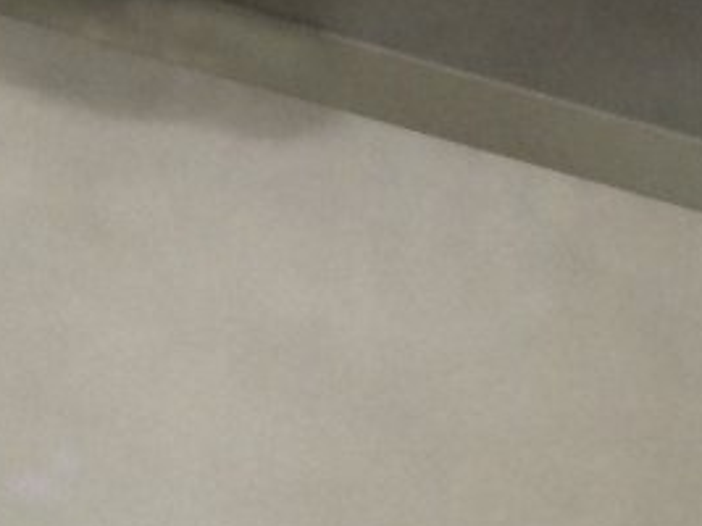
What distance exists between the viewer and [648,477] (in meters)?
0.362

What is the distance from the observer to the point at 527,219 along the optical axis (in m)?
0.398

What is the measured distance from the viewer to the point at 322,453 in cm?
34.9

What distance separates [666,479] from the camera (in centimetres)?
36.3

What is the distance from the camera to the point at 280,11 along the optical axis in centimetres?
39.2

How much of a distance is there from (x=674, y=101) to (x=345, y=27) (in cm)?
6.8

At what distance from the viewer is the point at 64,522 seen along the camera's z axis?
329 millimetres

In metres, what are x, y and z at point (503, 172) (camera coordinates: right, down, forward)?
(0.030, -0.018, 0.405)

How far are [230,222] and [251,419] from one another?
0.148 feet

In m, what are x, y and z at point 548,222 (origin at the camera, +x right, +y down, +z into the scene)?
(0.039, -0.008, 0.399)

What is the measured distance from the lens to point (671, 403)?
14.76 inches

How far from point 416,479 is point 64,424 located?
0.060 m

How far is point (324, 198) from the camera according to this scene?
389 millimetres

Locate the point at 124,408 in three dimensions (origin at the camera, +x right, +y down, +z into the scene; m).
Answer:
(-0.037, 0.024, 0.347)

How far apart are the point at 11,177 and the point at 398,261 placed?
0.072 m

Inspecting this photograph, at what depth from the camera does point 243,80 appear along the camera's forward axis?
0.403 metres
